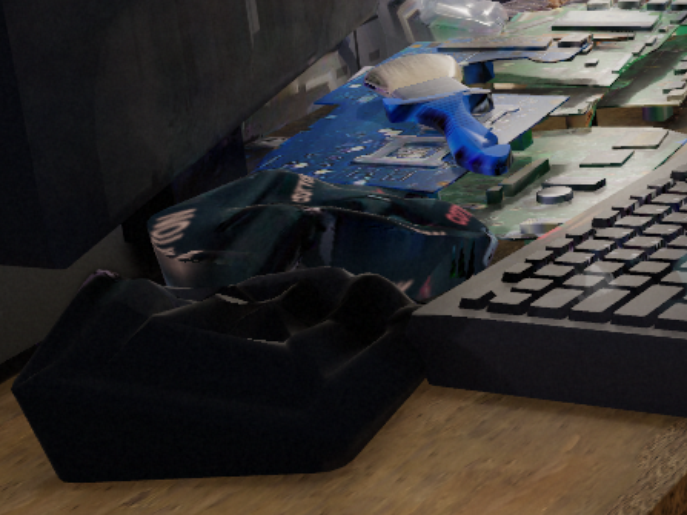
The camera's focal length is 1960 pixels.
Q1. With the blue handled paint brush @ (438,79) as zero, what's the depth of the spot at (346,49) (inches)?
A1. 8.9 in

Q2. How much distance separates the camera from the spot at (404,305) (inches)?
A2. 34.7 in

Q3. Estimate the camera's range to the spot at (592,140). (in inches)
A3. 45.2 in

